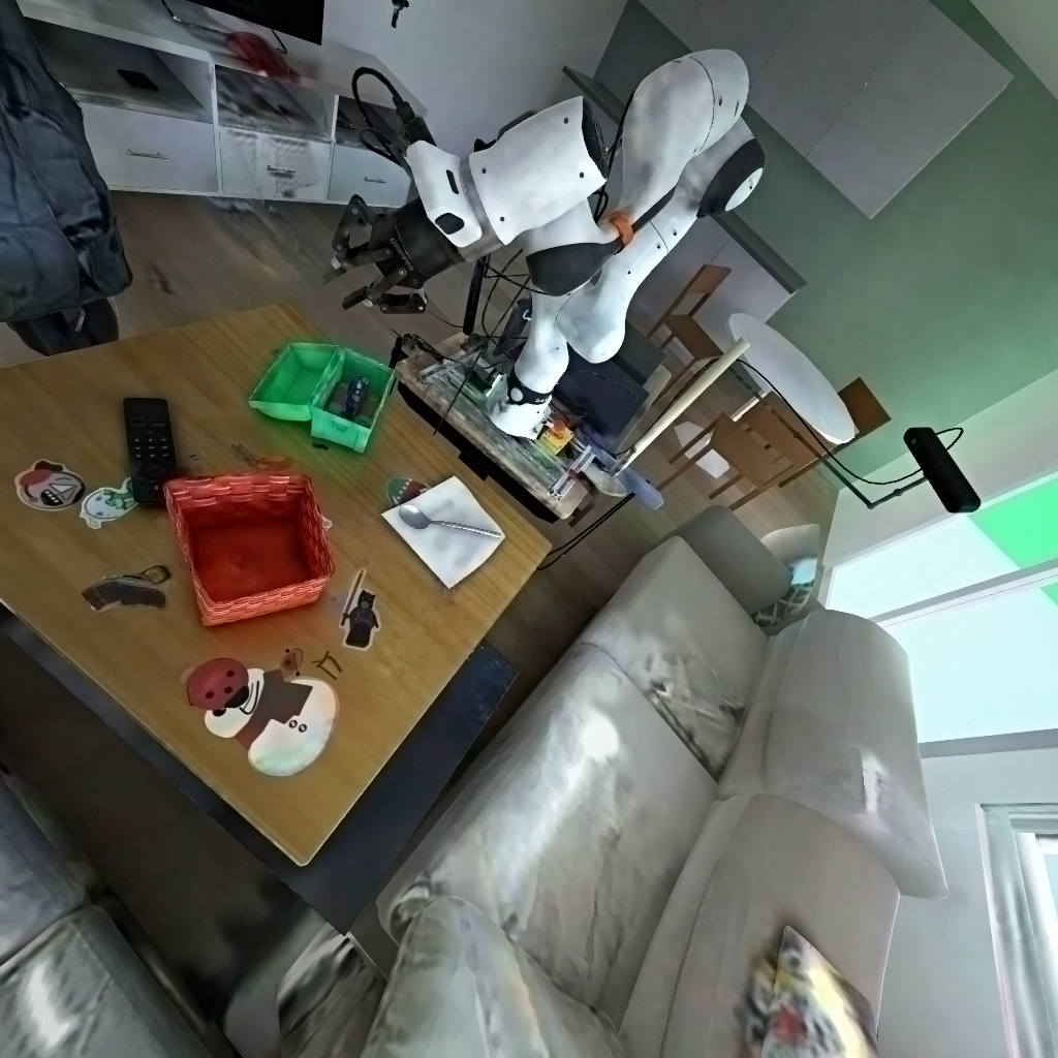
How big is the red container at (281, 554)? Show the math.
Real span ≈ 14.9 cm
Opposite edges: (235, 474), (270, 612)
Span in the image = √((270 − 235)² + (612 − 474)²) = 142 px
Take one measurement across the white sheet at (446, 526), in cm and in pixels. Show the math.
Real span ≈ 13.8 cm
Opposite edges: (419, 496), (481, 564)
Span in the image = √((481 − 419)² + (564 − 496)²) = 92 px
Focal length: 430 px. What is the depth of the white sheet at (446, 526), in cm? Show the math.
Distance from the camera = focal length × real span ÷ span in the image = 430 × 13.8 ÷ 92 = 64.5 cm
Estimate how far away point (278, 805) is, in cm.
40.4
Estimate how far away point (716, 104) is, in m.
0.569
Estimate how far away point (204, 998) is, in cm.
90.5
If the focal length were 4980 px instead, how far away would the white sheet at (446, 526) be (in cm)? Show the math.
Distance from the camera = focal length × real span ÷ span in the image = 4980 × 13.8 ÷ 92 = 747.0 cm
